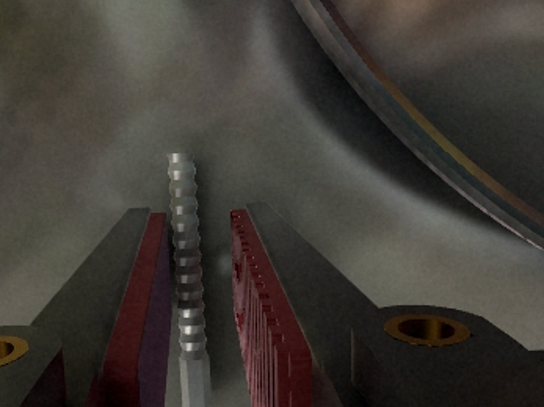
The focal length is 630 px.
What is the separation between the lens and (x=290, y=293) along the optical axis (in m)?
0.070

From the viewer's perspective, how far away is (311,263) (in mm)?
81

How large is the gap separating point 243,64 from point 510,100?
2.06 inches

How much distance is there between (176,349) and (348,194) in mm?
48

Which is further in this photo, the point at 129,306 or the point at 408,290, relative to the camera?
the point at 408,290

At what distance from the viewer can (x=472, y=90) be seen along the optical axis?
125mm

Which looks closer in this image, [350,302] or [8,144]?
[350,302]

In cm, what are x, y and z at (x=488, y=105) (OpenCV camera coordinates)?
(4.2, -1.9, 12.5)

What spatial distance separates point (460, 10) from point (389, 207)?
40mm

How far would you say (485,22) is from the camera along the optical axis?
12.5 centimetres

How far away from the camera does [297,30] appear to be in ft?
0.422

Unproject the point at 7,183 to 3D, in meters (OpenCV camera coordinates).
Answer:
(-0.053, -0.004, 0.123)

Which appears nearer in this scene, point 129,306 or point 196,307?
point 129,306

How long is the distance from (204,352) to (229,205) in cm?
3.0

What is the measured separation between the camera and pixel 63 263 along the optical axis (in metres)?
0.125

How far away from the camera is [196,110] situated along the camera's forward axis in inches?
4.99

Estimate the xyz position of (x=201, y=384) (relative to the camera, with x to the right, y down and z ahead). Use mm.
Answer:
(-14, 36, 123)

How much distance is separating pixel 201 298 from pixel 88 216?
28 millimetres

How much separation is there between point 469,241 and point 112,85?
0.080 meters

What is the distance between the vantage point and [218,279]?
5.06 inches

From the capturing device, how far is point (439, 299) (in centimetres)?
13.4
